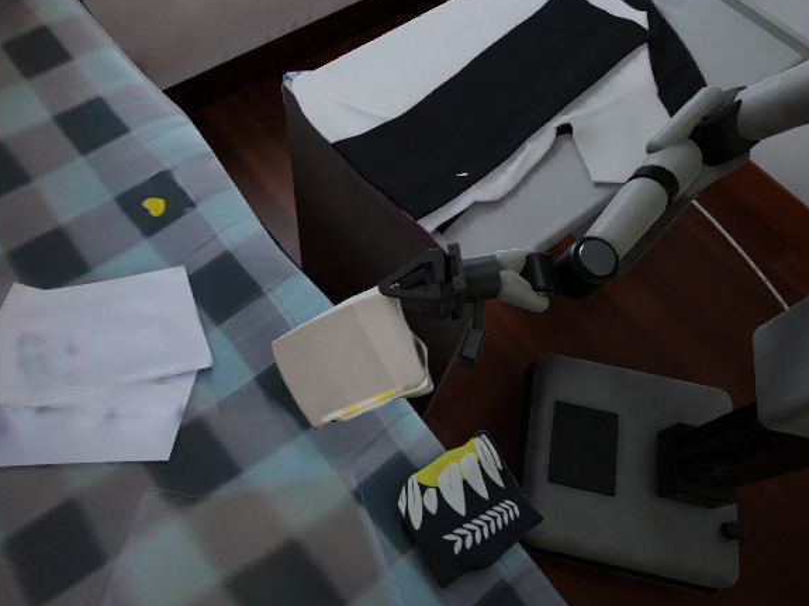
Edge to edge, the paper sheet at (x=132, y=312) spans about 28.3 cm.
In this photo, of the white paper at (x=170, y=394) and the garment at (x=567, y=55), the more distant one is the garment.
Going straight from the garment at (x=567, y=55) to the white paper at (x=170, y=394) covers 89.4 cm.
